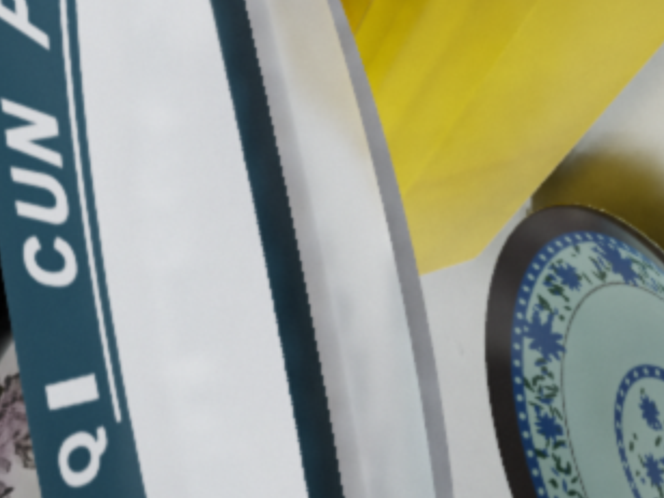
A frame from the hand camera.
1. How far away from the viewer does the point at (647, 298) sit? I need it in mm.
I'd say 408 millimeters.
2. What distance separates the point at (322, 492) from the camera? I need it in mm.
Looks like 72 millimeters.
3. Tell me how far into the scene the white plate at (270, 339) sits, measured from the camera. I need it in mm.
It's 145 millimeters away.
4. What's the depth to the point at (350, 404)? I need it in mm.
Roughly 73 millimeters from the viewpoint.
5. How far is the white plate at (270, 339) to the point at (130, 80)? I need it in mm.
About 62 millimeters apart.
